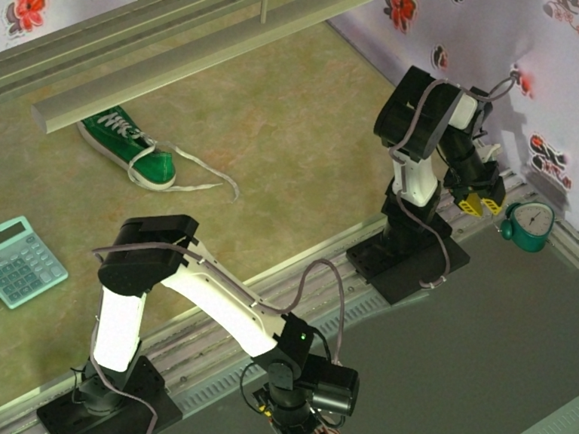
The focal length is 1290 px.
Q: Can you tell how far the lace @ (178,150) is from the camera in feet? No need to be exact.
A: 8 feet
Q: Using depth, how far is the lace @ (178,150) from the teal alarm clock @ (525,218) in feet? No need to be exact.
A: 2 feet
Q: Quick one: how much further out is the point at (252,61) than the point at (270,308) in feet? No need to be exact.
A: 3 feet
